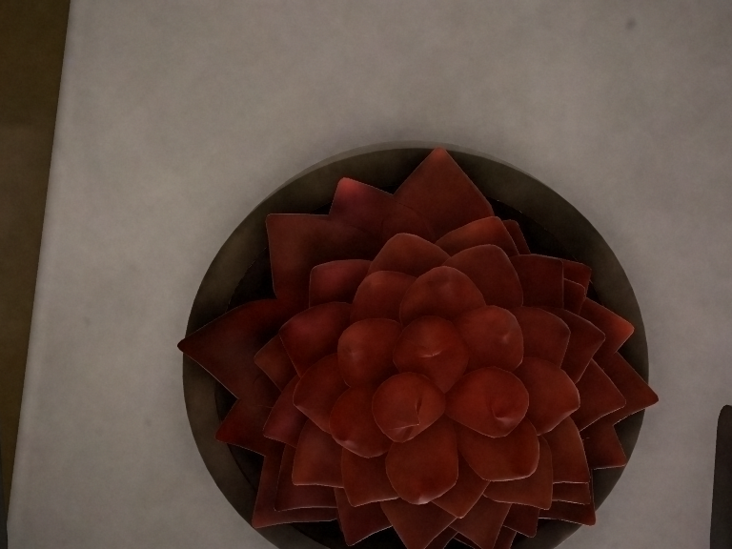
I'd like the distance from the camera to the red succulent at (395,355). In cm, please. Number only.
11.4
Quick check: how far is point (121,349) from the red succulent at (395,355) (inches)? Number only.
3.4
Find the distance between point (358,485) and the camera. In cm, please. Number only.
11.8
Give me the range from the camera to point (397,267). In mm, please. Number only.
117
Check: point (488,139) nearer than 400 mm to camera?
yes
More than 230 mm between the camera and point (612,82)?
no
